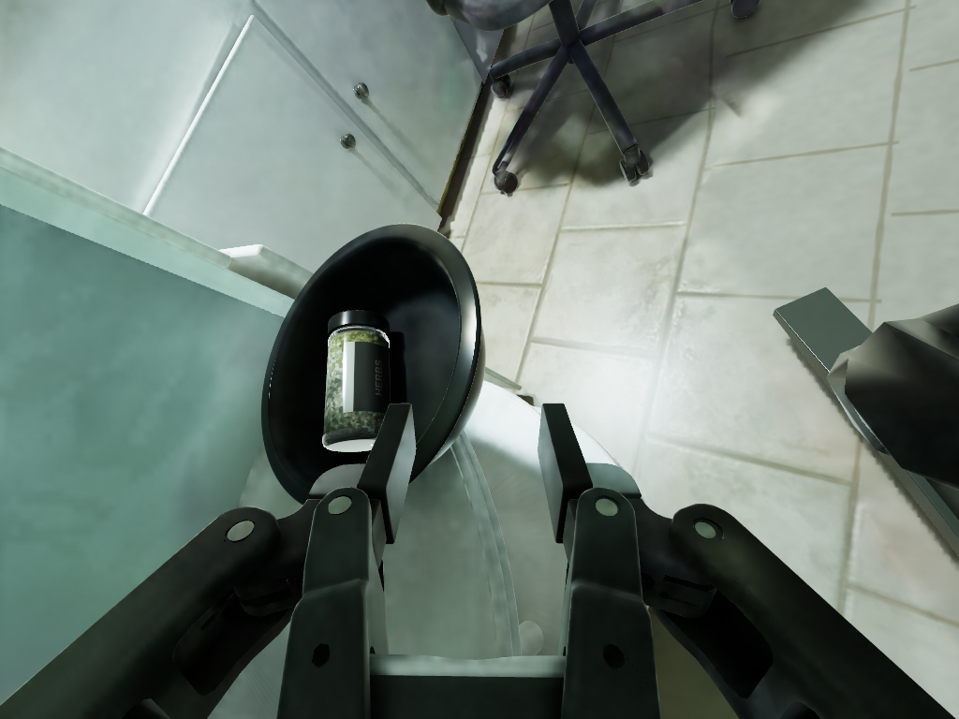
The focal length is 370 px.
Q: Project the fingertip-to-spice jar at pixel (x=349, y=383) vector onto the approach axis: how long is it?
A: ~9.9 cm
Q: From the fingertips, how far forward (along the gripper axis) is point (x=54, y=395)?
A: ~9.2 cm
Q: Estimate how much forward motion is left before the fingertips draw level with point (x=32, y=514).
A: ~5.7 cm
Q: Does the end effector need a leftward or rightward shift to align with the spice jar at pixel (x=349, y=383)?
A: left
Q: How far do I shift left or right to line up with point (x=32, y=514)?
A: 28.0 cm left
